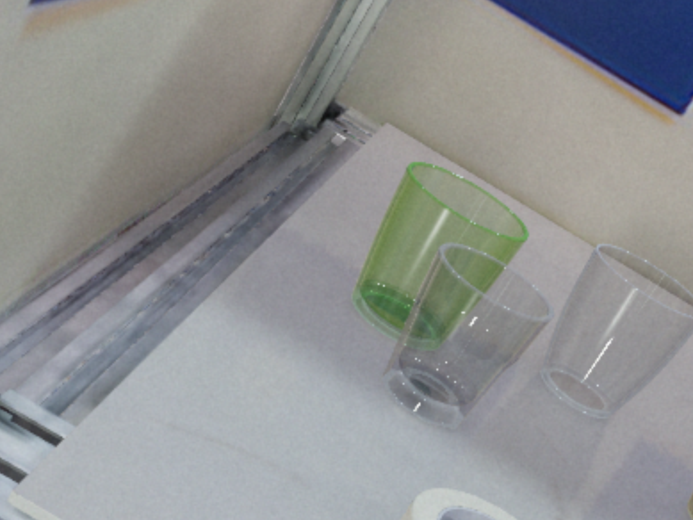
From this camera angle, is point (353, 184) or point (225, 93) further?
point (353, 184)

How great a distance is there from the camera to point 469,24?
1.058m

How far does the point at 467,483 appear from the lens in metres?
0.582

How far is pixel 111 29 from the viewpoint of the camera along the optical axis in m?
0.517

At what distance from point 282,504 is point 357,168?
0.466 metres

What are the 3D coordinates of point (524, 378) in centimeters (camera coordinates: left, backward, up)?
(-10.2, -73.3, -6.8)

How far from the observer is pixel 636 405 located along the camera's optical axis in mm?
789

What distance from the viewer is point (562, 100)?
106.0 cm

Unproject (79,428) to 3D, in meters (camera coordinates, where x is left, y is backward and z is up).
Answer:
(0.095, -0.469, -0.060)

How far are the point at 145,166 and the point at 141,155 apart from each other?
0.075 feet

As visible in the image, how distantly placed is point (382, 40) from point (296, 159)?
22.5 cm

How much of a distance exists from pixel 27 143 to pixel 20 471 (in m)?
0.128

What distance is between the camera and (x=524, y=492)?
60.4cm

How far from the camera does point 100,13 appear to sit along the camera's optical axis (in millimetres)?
494

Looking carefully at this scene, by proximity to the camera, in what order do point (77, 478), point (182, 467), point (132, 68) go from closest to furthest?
point (77, 478) < point (182, 467) < point (132, 68)

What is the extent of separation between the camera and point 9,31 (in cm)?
41.9

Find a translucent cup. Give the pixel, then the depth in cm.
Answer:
[597,358], 71.0 cm

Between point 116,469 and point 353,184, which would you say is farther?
point 353,184

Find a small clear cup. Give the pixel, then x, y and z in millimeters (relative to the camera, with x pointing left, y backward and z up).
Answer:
(460, 317), at (-52, -590, -27)
